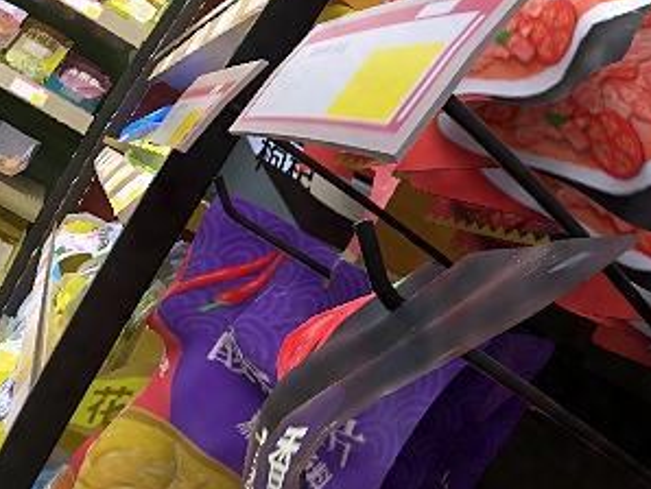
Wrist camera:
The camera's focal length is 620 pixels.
Q1. Distance from camera to the price tag holder at [210, 108]: does it exceed 500mm? Return a boolean.
A1. false

Q2. Could you estimate how far the spot at [560, 289] is from the camera?
A2. 91mm

Q3. Say the depth of the spot at [549, 332].
A3. 459mm

Q4. Is it more than 400mm from the camera to the spot at [505, 158]? Return a boolean.
A4. false

Q5. 200mm: is the spot at [396, 422] farther than that from the camera? Return a boolean.
A5. true

Q6. From this vantage point, how far off is the spot at [488, 394]?
A6. 280mm

Q7. what is distance of the spot at [632, 418] to the camera
A7. 350mm

Q8. From this vantage point, how far off is the spot at [188, 470]?
A8. 301mm

